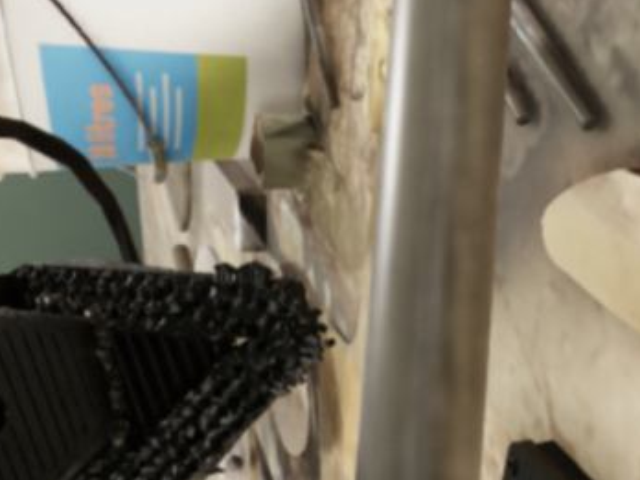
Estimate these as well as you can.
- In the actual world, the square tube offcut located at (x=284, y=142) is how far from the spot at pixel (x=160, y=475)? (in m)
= 0.605
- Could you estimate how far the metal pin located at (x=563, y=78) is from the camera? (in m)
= 0.345
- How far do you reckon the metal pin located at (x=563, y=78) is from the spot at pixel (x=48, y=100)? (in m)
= 0.544
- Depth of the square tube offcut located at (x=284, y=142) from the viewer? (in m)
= 0.745
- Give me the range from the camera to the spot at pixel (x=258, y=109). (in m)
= 0.812
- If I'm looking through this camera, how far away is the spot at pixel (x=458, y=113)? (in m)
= 0.070
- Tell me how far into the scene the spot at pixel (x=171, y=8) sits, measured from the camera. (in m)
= 0.749
